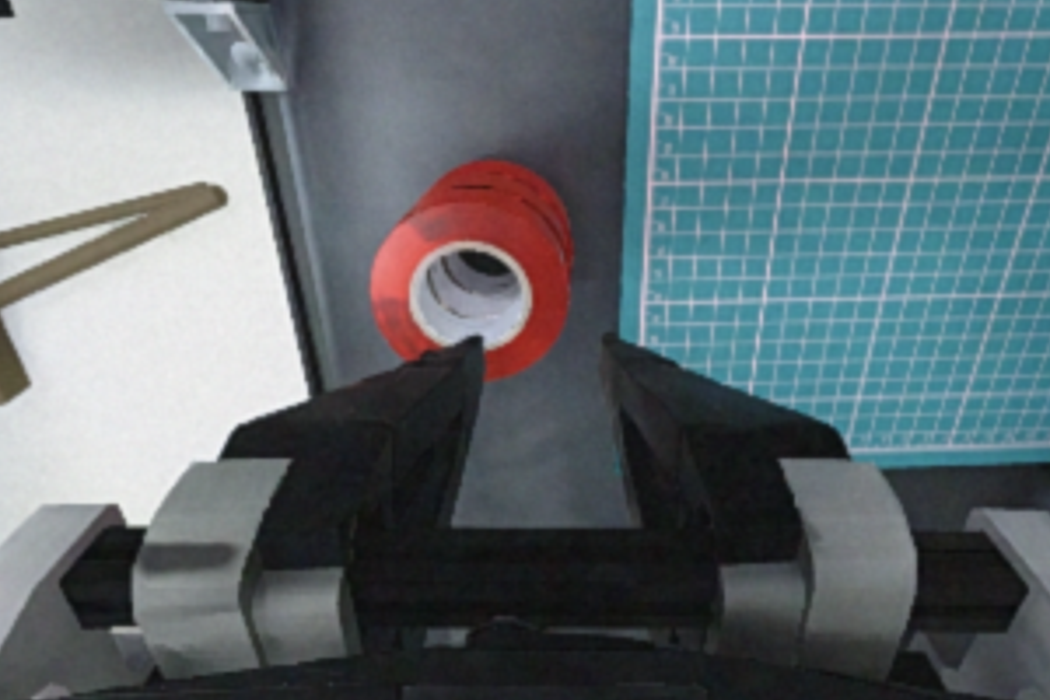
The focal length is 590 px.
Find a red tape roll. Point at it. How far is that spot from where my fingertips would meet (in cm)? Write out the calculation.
Where the fingertips would meet: pixel (547, 357), depth ≈ 16.4 cm
Red tape roll: pixel (449, 215), depth ≈ 16.8 cm
Ahead = object depth - fingertip depth = 16.8 - 16.4 = 0.4 cm
Right of the fingertips ≈ -2.8 cm
Down from the fingertips ≈ -4.0 cm
Distance = √(ahead² + right² + down²) = √(0.4² + (-2.8)² + (-4.0)²) = 4.9 cm
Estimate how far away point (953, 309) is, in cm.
24.9
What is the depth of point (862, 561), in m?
0.075
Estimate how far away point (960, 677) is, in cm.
9.3
